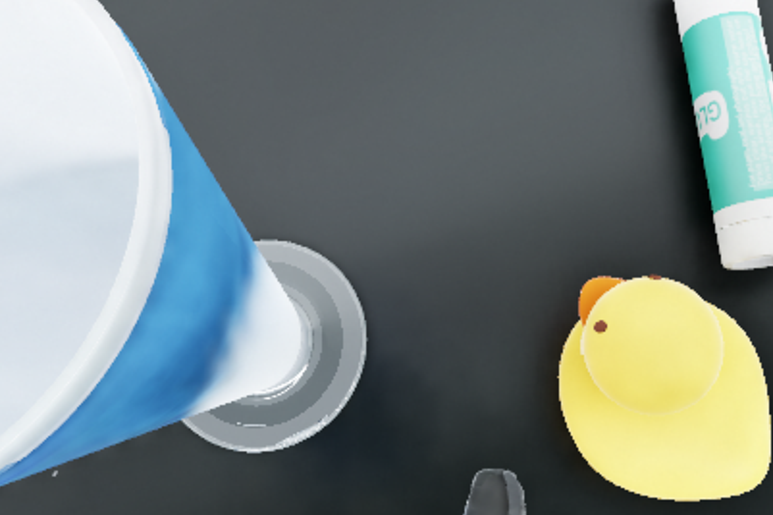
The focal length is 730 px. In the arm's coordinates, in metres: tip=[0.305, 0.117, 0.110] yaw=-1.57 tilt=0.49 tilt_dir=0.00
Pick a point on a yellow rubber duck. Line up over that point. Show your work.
Yellow rubber duck: pixel (671, 425)
Going straight down, the gripper lands at: (681, 486)
Offset right in the picture ≈ -0.002 m
Offset up in the picture ≈ 0.012 m
Picture right, in the arm's axes = (cos(yaw), sin(yaw)) = (cos(-1.57), sin(-1.57)) = (0.001, -1.000)
Picture up, in the arm's axes = (-sin(yaw), cos(yaw)) = (1.000, 0.001)
Move = offset right × picture right + offset up × picture up = -0.002 × (0.001, -1.000) + 0.012 × (1.000, 0.001) = (0.012, 0.002) m
Target = tip + move = (0.305, 0.117) + (0.012, 0.002) = (0.317, 0.119) m
Distance to move = √(0.012² + 0.002²) = 0.012 m
Lined up to begin with (within 0.02 m)? 0.012 < 0.02, so yes
